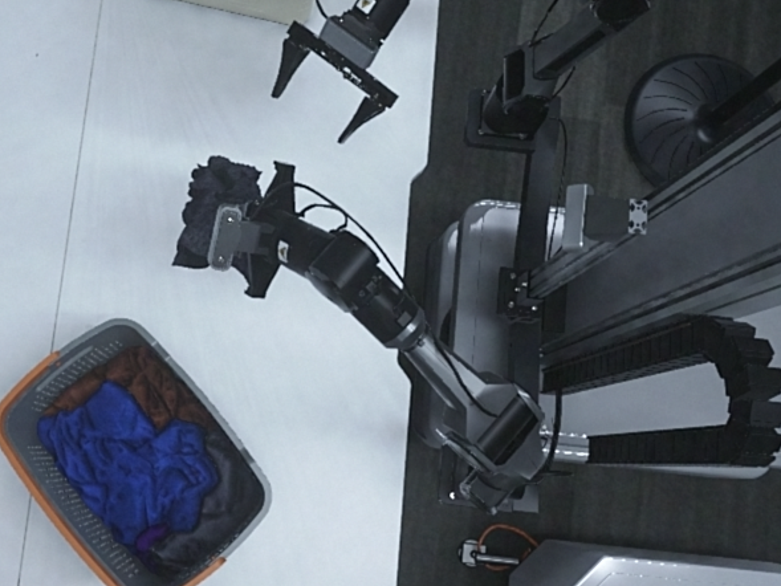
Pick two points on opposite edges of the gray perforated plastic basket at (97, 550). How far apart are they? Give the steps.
True size ≈ 38.3 cm
Opposite edges: (47, 356), (217, 569)
Size in the image = √((217 - 47)² + (569 - 356)²) = 273 px
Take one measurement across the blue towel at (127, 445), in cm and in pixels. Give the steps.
True size ≈ 26.5 cm
Opposite edges: (89, 397), (193, 527)
Size in the image = √((193 - 89)² + (527 - 397)²) = 166 px
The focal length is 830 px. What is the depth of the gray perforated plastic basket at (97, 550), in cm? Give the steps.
Distance = focal length × true size / size in the image = 830 × 38.3 / 273 = 116.4 cm
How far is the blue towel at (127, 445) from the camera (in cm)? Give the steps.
Distance = focal length × true size / size in the image = 830 × 26.5 / 166 = 132.5 cm
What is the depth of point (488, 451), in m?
0.906
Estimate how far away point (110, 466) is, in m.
1.306
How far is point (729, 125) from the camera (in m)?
2.215
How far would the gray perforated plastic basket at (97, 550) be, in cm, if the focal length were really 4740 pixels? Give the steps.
Distance = focal length × true size / size in the image = 4740 × 38.3 / 273 = 665.0 cm
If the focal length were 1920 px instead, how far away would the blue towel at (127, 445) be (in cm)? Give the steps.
Distance = focal length × true size / size in the image = 1920 × 26.5 / 166 = 306.5 cm
